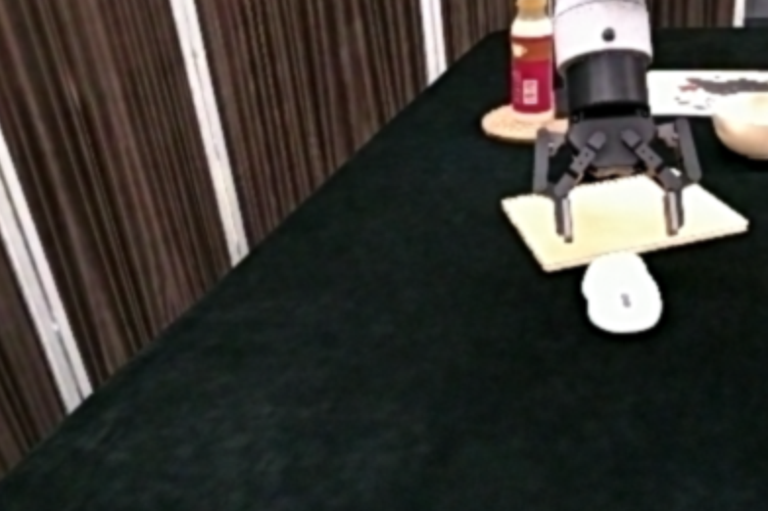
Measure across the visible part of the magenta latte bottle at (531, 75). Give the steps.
Real size ≈ 15.6 cm
Endpoints: (531, 8), (531, 122)
Apparent size = 122 − 8 = 114 px
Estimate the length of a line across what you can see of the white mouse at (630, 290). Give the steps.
Real size ≈ 6.0 cm
Endpoints: (588, 301), (656, 284)
Apparent size = √((656 − 588)² + (301 − 284)²) = 70 px
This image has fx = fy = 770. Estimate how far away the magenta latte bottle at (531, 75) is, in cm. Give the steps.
Distance = focal length × real size / apparent size = 770 × 15.6 / 114 = 105.4 cm
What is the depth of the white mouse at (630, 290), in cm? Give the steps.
Distance = focal length × real size / apparent size = 770 × 6.0 / 70 = 66.0 cm
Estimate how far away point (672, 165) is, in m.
0.936
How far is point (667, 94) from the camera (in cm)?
116.6
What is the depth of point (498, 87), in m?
1.289
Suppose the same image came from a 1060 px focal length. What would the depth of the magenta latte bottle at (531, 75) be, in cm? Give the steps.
Distance = focal length × real size / apparent size = 1060 × 15.6 / 114 = 145.1 cm
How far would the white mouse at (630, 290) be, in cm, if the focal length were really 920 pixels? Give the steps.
Distance = focal length × real size / apparent size = 920 × 6.0 / 70 = 78.9 cm
